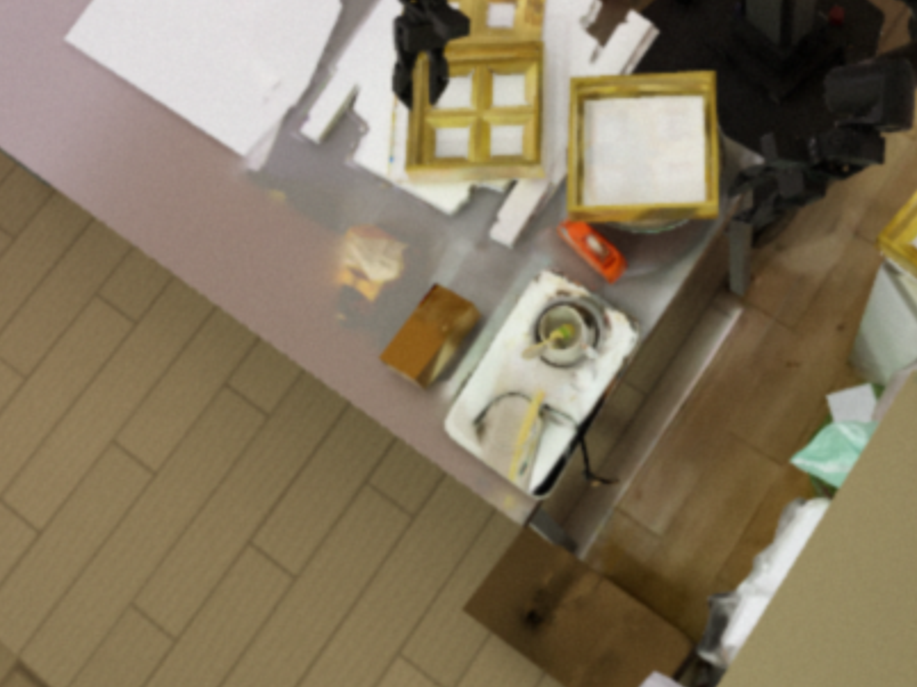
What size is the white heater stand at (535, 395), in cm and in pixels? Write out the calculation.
Physical span: about 35.9 cm
Edge pixels: (491, 467), (599, 294)
Apparent span = sqrt((599 - 491)^2 + (467 - 294)^2) = 204 px
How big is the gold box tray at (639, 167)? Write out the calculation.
Physical span: about 26.3 cm
Edge pixels: (568, 149), (718, 144)
Apparent span = sqrt((718 - 568)^2 + (149 - 144)^2) = 150 px
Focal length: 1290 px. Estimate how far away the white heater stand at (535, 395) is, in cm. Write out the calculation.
Distance = focal length * physical span / apparent span = 1290 * 35.9 / 204 = 227.0 cm
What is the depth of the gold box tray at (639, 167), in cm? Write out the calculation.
Distance = focal length * physical span / apparent span = 1290 * 26.3 / 150 = 226.2 cm
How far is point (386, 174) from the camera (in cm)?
246.8
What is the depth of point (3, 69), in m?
2.71
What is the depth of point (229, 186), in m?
2.53
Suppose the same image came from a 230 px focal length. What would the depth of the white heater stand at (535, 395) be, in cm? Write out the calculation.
Distance = focal length * physical span / apparent span = 230 * 35.9 / 204 = 40.5 cm
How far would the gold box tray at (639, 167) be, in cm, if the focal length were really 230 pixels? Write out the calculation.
Distance = focal length * physical span / apparent span = 230 * 26.3 / 150 = 40.3 cm
